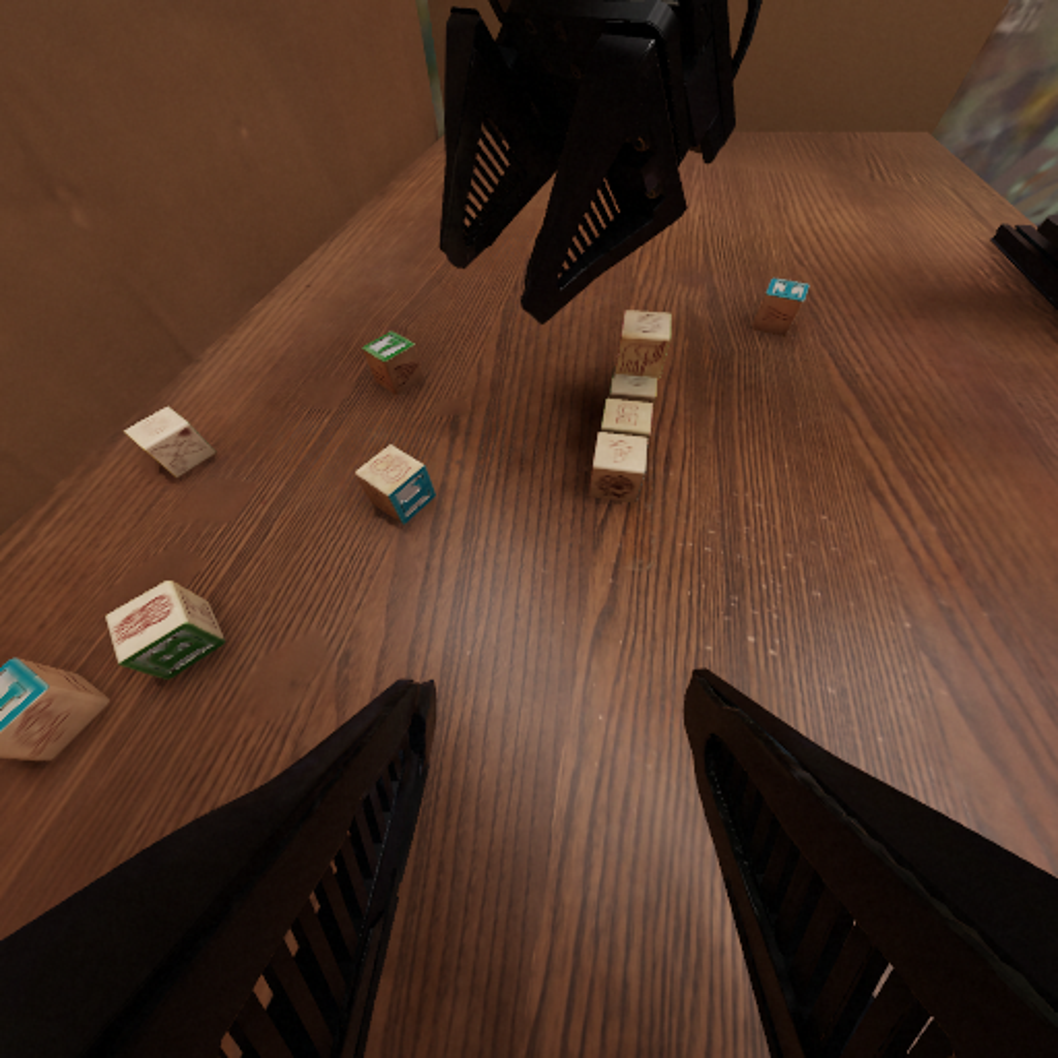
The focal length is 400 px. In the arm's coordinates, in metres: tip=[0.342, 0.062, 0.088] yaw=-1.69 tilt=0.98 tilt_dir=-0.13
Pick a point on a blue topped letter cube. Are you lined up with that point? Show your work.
Blue topped letter cube: at (40, 728)
Where the gripper would land, going straight down: (553, 745)
Gap right in the picture ~ -0.224 m
Gap up in the picture ~ 0.011 m
Picture right, in the arm's axes = (cos(yaw), sin(yaw)) = (cos(-1.69), sin(-1.69)) = (-0.119, -0.993)
Picture up, in the arm's axes = (-sin(yaw), cos(yaw)) = (0.993, -0.119)
Move = gap right * picture right + gap up * picture up = -0.224 * (-0.119, -0.993) + 0.011 * (0.993, -0.119) = (0.038, 0.221) m
New position = tip + move = (0.342, 0.062) + (0.038, 0.221) = (0.380, 0.283) m
Distance to move = sqrt(0.038**2 + 0.221**2) = 0.224 m
Lined up (within 0.02 m)? 0.224 >= 0.02, so no
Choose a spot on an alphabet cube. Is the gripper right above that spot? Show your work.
Alphabet cube: at (174, 627)
Where the gripper would land, going straight down: (553, 745)
Gap right in the picture ~ -0.173 m
Gap up in the picture ~ 0.051 m
Picture right, in the arm's axes = (cos(yaw), sin(yaw)) = (cos(-1.69), sin(-1.69)) = (-0.119, -0.993)
Picture up, in the arm's axes = (-sin(yaw), cos(yaw)) = (0.993, -0.119)
Move = gap right * picture right + gap up * picture up = -0.173 * (-0.119, -0.993) + 0.051 * (0.993, -0.119) = (0.071, 0.166) m
New position = tip + move = (0.342, 0.062) + (0.071, 0.166) = (0.413, 0.228) m
Distance to move = sqrt(0.071**2 + 0.166**2) = 0.181 m
Lined up (within 0.02 m)? 0.181 >= 0.02, so no
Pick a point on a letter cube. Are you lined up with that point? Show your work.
Letter cube: at (629, 420)
Where the gripper would land, going straight down: (553, 745)
Gap right in the picture ~ 0.057 m
Gap up in the picture ~ 0.176 m
Picture right, in the arm's axes = (cos(yaw), sin(yaw)) = (cos(-1.69), sin(-1.69)) = (-0.119, -0.993)
Picture up, in the arm's axes = (-sin(yaw), cos(yaw)) = (0.993, -0.119)
Move = gap right * picture right + gap up * picture up = 0.057 * (-0.119, -0.993) + 0.176 * (0.993, -0.119) = (0.168, -0.078) m
New position = tip + move = (0.342, 0.062) + (0.168, -0.078) = (0.510, -0.016) m
Distance to move = sqrt(0.168**2 + (-0.078)**2) = 0.185 m
Lined up (within 0.02 m)? 0.185 >= 0.02, so no
